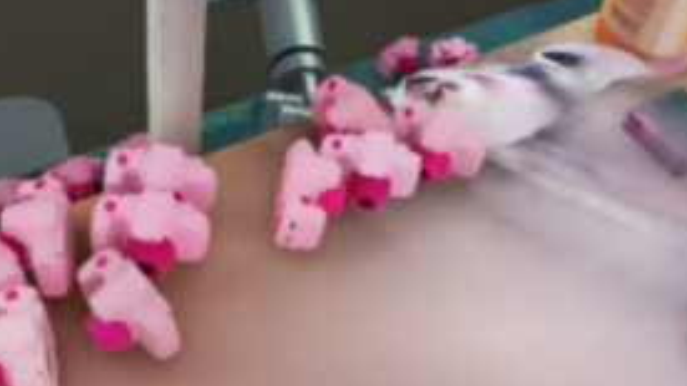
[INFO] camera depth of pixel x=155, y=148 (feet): 2.3
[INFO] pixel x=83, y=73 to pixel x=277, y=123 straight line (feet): 5.7
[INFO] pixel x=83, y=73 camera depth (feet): 8.6
